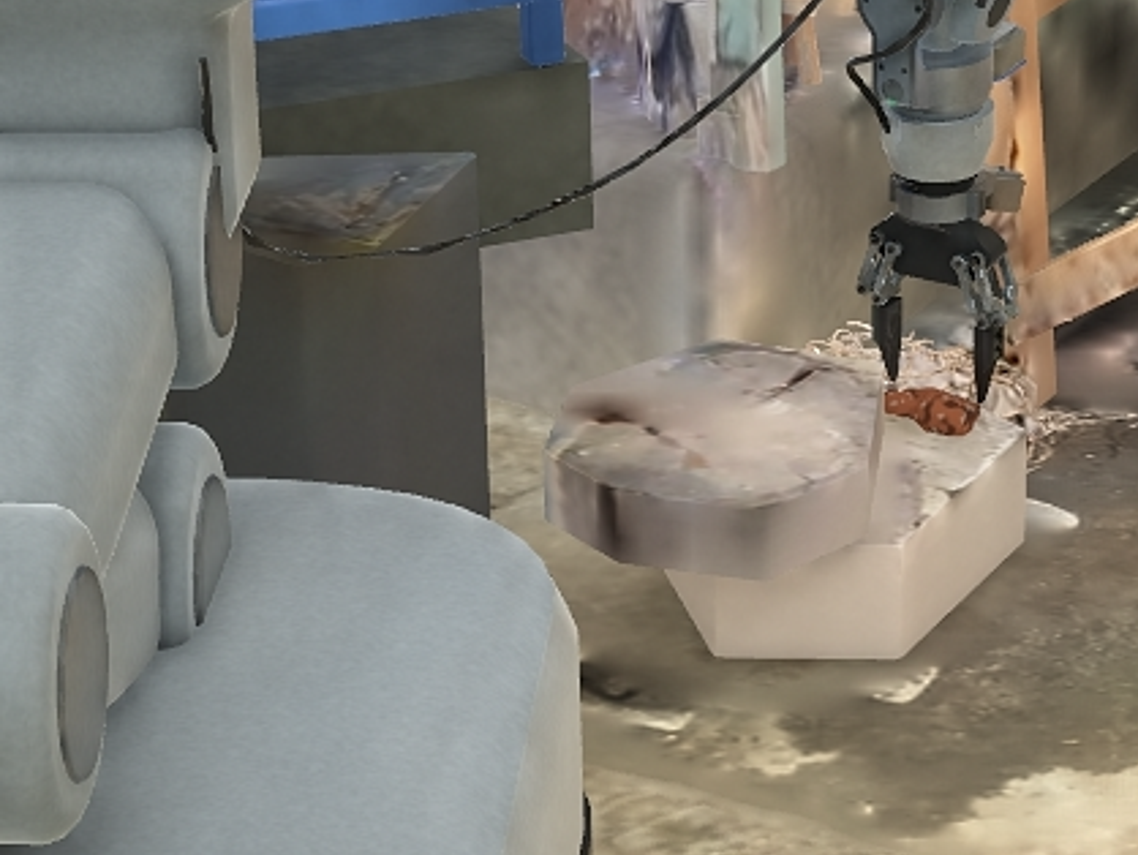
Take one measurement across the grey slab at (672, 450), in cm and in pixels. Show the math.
True span: about 21.9 cm
Endpoints: (550, 433), (876, 480)
Span in pixels = sqrt((876 - 550)^2 + (480 - 433)^2) = 329 px
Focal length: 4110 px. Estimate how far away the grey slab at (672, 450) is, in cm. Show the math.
Distance = focal length * true span / span in pixels = 4110 * 21.9 / 329 = 273.6 cm
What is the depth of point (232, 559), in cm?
223.0
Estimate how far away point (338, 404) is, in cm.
245.7
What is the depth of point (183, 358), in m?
2.176
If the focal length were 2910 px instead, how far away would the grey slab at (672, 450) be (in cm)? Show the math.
Distance = focal length * true span / span in pixels = 2910 * 21.9 / 329 = 193.7 cm
